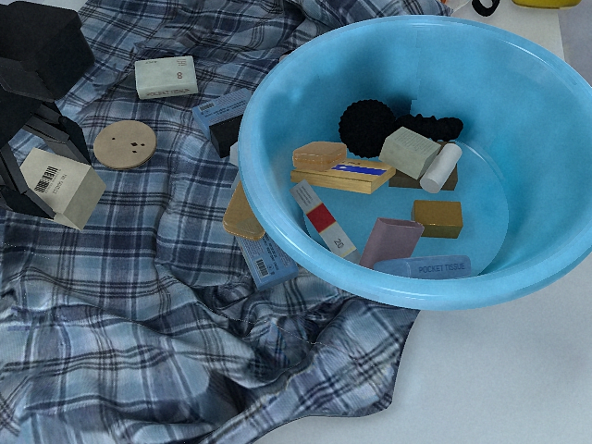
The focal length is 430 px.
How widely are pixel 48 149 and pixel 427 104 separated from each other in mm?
438

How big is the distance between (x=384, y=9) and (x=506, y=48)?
148 millimetres

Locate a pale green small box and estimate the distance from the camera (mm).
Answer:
[402, 147], 431 mm

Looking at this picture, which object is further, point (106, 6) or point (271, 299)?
point (106, 6)

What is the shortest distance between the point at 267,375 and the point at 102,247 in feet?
0.71

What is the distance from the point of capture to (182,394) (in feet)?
1.17

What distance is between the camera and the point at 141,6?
617 millimetres

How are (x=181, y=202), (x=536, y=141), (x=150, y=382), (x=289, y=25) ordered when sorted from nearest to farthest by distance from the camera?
1. (x=150, y=382)
2. (x=536, y=141)
3. (x=181, y=202)
4. (x=289, y=25)

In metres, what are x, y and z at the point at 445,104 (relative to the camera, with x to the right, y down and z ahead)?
(0.169, -0.133, 0.485)

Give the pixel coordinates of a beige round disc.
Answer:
(124, 151)

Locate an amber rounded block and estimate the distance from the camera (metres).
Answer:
(335, 155), 0.439 metres

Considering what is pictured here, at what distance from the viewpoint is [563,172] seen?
37.4 cm

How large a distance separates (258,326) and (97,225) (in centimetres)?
21.2

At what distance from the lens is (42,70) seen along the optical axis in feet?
0.73

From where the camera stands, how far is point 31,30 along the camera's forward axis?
0.746 feet

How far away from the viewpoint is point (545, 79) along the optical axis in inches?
15.61

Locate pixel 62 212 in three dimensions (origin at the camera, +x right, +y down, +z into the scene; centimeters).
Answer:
(-20.6, -0.9, 37.8)

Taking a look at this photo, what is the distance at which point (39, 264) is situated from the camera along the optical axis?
1.386 feet

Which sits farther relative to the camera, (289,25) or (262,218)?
(289,25)

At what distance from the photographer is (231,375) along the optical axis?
0.34m
